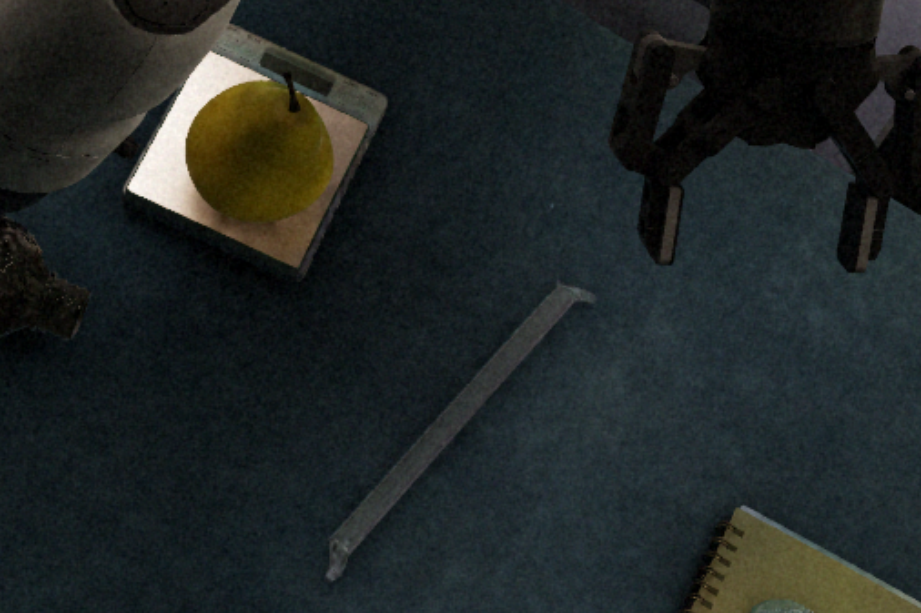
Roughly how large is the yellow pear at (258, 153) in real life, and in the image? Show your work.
Real span ≈ 7.3 cm
Endpoints: (226, 89), (289, 216)
Apparent span = √((289 − 226)² + (216 − 89)²) = 142 px
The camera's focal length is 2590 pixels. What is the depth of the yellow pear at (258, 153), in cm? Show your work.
Distance = focal length × real span ÷ apparent span = 2590 × 7.3 ÷ 142 = 133.1 cm
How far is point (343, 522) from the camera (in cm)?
128.6
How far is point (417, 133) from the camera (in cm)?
142.0
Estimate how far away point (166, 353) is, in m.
1.319
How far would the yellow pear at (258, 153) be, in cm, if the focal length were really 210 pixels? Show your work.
Distance = focal length × real span ÷ apparent span = 210 × 7.3 ÷ 142 = 10.8 cm
